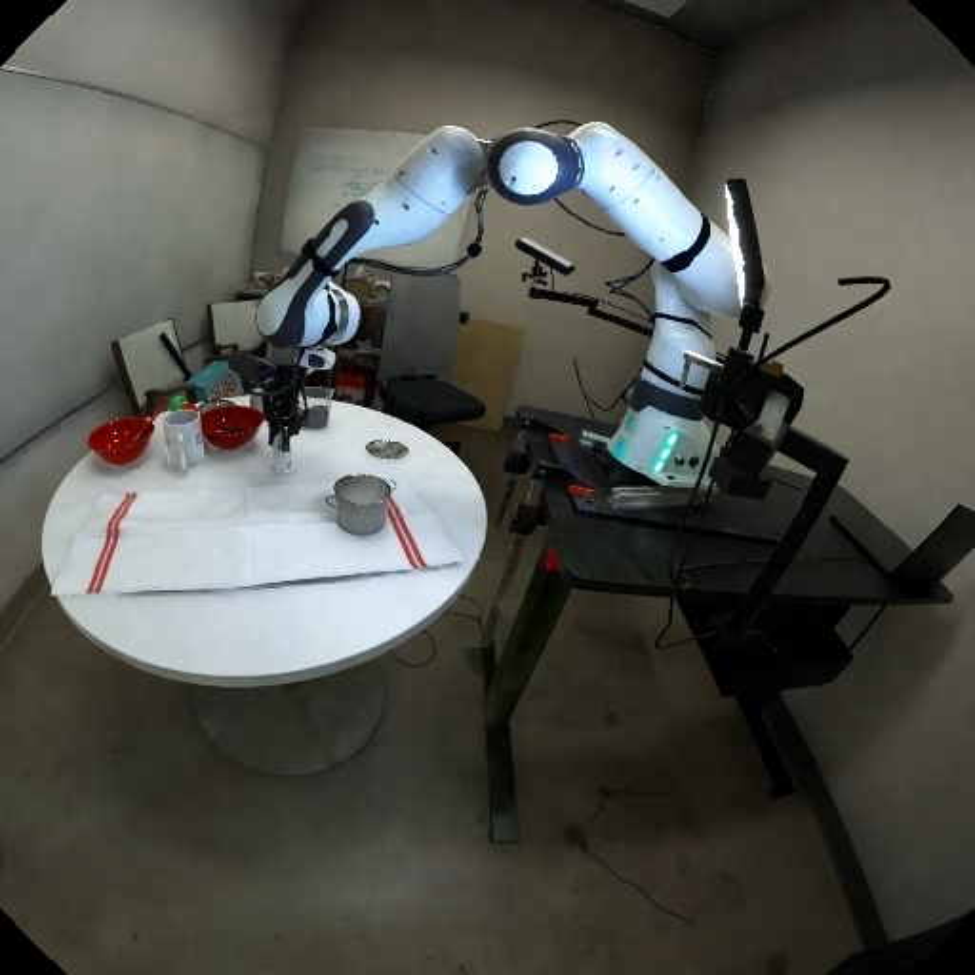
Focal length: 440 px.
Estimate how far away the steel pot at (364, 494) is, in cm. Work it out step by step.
True size ≈ 8.7 cm
Edges: (335, 504), (388, 504)
Size in pixels = 388 - 335 = 53 px
Depth = focal length · true size / size in pixels = 440 · 8.7 / 53 = 72.2 cm
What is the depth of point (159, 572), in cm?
52.3
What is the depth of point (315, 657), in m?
0.49
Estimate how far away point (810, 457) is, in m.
0.36
